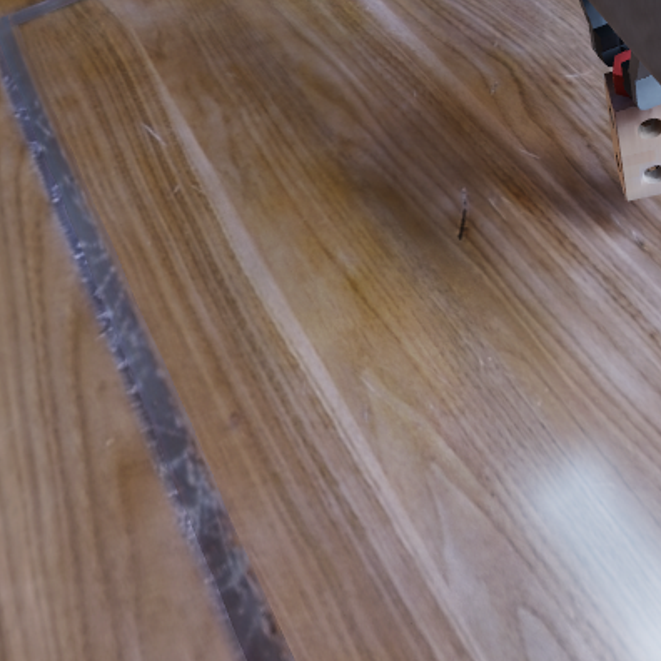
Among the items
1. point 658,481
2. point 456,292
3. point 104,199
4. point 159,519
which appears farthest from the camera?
point 104,199

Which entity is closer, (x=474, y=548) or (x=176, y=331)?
(x=474, y=548)

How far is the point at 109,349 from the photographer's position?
1.293 feet

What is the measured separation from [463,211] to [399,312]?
7.7 cm

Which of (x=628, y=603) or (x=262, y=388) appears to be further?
(x=262, y=388)

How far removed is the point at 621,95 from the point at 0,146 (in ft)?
1.360

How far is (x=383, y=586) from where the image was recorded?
0.313 metres

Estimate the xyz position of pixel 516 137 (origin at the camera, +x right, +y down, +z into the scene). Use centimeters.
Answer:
(11.8, -12.2, 41.4)

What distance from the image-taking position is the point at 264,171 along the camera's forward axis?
1.433 ft

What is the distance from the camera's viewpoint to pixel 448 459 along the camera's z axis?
0.332 metres

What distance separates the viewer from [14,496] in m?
0.364

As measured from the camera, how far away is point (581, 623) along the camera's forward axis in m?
0.291

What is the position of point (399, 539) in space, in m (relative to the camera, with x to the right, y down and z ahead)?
(0.032, 0.093, 0.320)

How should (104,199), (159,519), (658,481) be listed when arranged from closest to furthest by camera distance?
(658,481)
(159,519)
(104,199)

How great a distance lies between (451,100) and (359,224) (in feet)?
0.377

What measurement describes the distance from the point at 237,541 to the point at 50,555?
9.0 cm

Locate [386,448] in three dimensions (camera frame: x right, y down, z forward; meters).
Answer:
(0.028, 0.056, 0.340)

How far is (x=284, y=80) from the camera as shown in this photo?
1.553 feet

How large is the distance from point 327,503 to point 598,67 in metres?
0.328

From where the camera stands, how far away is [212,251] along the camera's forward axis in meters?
0.414

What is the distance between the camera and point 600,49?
291mm

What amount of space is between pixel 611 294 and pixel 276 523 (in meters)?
0.206
